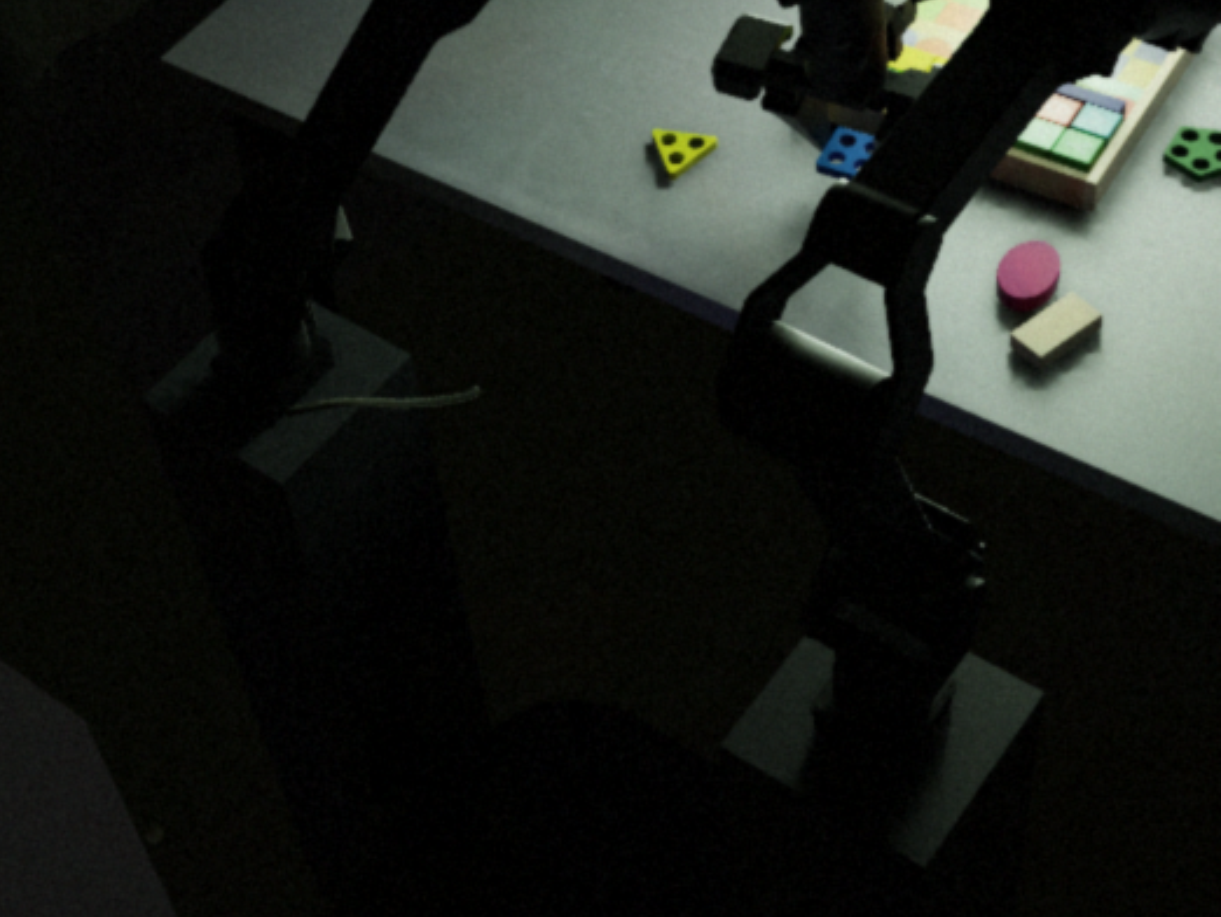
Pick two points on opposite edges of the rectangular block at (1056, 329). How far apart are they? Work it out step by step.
Physical size: about 6.1 cm
Edge pixels: (1020, 355), (1090, 306)
Apparent size = sqrt((1090 - 1020)^2 + (355 - 306)^2) = 85 px
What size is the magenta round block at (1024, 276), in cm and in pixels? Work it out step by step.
Physical size: about 4.3 cm
Edge pixels: (996, 276), (1059, 276)
Apparent size = 1059 - 996 = 63 px
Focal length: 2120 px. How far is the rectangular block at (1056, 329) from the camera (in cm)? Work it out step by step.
Distance = focal length * physical size / apparent size = 2120 * 6.1 / 85 = 152.1 cm
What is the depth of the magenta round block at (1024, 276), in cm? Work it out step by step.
Distance = focal length * physical size / apparent size = 2120 * 4.3 / 63 = 144.7 cm
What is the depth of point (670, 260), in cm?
155.7
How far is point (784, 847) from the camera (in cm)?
131.3
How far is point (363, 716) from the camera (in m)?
1.69
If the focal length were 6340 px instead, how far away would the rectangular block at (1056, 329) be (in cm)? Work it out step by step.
Distance = focal length * physical size / apparent size = 6340 * 6.1 / 85 = 455.0 cm
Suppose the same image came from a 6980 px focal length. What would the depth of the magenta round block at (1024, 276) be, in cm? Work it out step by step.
Distance = focal length * physical size / apparent size = 6980 * 4.3 / 63 = 476.4 cm
